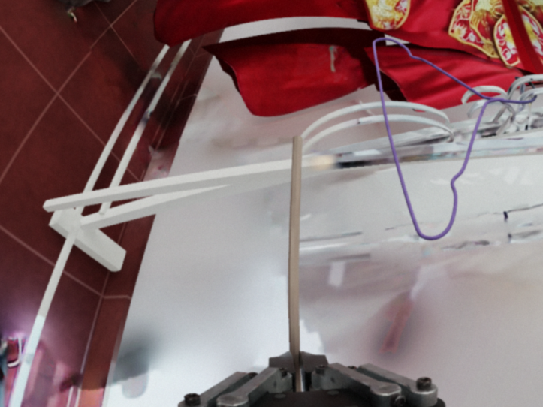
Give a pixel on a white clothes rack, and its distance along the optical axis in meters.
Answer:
(184, 196), 0.689 meters

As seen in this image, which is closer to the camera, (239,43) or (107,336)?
(107,336)

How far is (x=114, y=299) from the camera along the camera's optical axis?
869mm

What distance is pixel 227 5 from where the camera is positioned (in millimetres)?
882

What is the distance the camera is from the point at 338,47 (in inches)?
39.16

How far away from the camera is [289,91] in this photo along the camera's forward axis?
41.90 inches

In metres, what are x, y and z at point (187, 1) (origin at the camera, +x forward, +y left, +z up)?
(0.895, 0.233, 0.574)

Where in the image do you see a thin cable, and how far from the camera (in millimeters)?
(292, 261), 226 millimeters

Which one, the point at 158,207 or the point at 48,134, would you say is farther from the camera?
the point at 48,134

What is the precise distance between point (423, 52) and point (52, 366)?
118.3 cm

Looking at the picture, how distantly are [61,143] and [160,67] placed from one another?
631 millimetres

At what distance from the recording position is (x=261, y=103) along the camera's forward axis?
1090 millimetres

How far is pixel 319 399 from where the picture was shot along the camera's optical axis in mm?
117

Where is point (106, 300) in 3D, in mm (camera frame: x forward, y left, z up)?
(878, 444, -258)

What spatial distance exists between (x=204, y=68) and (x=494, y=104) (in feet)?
4.244

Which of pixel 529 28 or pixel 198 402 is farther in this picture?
pixel 529 28

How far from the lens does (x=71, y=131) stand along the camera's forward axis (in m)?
0.873

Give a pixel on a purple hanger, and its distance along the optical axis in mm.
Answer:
(454, 209), 370 mm

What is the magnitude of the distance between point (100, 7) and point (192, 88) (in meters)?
0.506

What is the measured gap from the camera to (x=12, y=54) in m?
0.693
